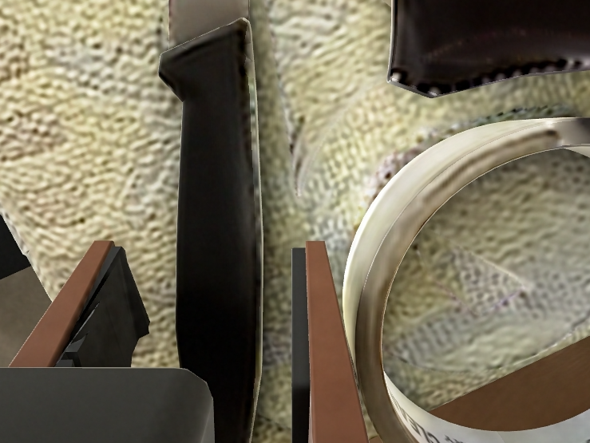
The camera is separated from point (x=322, y=186) by 12 cm.
The camera is separated from the black handled knife at (x=231, y=215) by 11 cm.
The camera is separated from point (x=283, y=393) by 14 cm.
The camera is separated from the clear tape roll at (x=395, y=219) by 10 cm.
The camera is separated from point (x=301, y=217) by 13 cm.
The camera is separated from point (x=330, y=344) by 8 cm.
The picture puts point (x=437, y=297) at a depth of 13 cm.
The estimated distance from point (x=330, y=344) to the clear tape roll at (x=395, y=219) is 3 cm.
